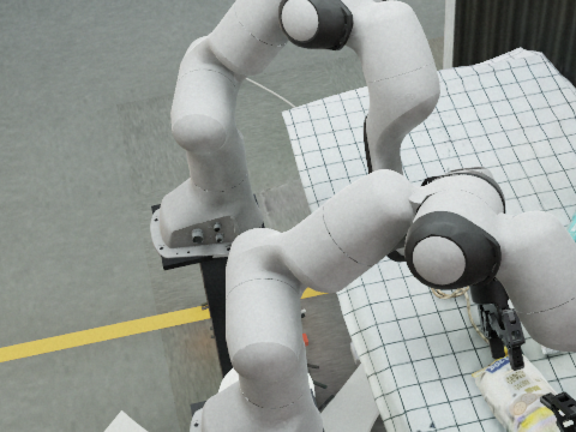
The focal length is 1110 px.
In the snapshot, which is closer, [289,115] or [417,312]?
[417,312]

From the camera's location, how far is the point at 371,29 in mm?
1692

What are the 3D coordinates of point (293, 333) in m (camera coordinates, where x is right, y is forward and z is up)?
(0.008, 1.560, -0.164)

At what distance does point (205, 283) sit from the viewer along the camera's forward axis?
7.317 feet

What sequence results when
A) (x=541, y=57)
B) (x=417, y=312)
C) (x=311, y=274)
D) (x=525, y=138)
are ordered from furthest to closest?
1. (x=541, y=57)
2. (x=525, y=138)
3. (x=417, y=312)
4. (x=311, y=274)

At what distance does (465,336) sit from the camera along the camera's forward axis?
198.7cm

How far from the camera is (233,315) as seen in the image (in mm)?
1578

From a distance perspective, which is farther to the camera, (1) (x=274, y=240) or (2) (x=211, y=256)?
(2) (x=211, y=256)

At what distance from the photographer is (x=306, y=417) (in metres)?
1.796

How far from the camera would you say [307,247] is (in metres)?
1.515

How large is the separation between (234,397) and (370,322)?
1.133 ft

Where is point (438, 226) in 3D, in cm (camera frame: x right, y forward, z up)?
(18.7, 138.0, -1.3)

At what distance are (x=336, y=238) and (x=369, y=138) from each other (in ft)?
1.134

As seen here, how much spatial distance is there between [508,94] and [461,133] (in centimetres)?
16.5

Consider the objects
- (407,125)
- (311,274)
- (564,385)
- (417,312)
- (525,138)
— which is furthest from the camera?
(525,138)

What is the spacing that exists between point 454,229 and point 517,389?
0.561 meters

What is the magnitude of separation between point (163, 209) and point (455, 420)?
2.297ft

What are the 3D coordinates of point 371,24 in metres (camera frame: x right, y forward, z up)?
(0.127, 1.691, 0.291)

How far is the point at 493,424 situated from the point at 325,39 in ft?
2.293

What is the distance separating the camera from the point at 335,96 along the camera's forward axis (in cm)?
248.2

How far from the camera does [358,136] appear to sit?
93.56 inches

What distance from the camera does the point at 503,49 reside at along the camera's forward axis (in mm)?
2779
